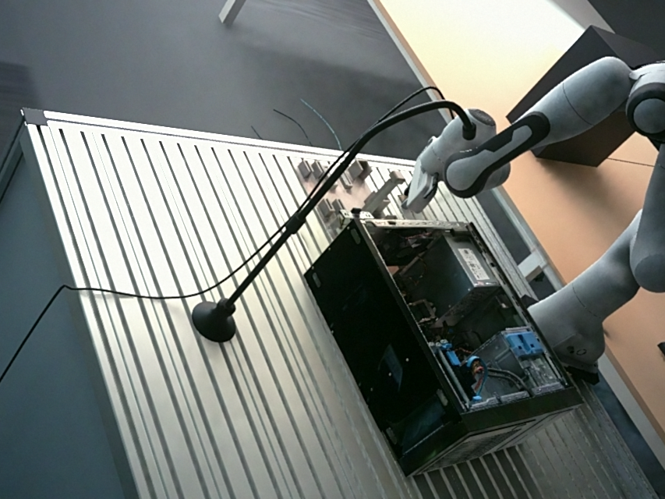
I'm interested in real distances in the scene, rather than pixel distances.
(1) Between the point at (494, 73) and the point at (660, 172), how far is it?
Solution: Around 1.5 metres.
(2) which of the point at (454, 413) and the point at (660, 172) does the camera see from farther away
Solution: the point at (660, 172)
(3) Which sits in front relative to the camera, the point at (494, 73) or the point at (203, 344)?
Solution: Should be the point at (203, 344).
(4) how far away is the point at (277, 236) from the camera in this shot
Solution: The point at (277, 236) sits about 1.6 metres away.
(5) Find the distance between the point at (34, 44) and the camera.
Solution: 2.8 metres.
